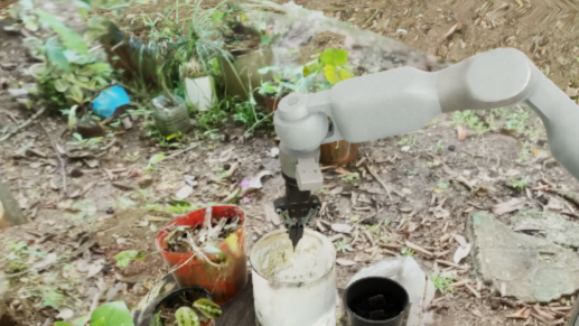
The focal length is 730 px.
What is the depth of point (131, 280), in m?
2.765
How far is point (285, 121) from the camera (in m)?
1.253
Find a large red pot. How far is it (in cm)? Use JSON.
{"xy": [216, 257], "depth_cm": 161.1}
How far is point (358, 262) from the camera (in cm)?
286.3
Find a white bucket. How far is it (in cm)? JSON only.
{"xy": [280, 317], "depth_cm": 151.1}
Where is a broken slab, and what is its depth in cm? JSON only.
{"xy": [550, 262], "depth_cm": 284.6}
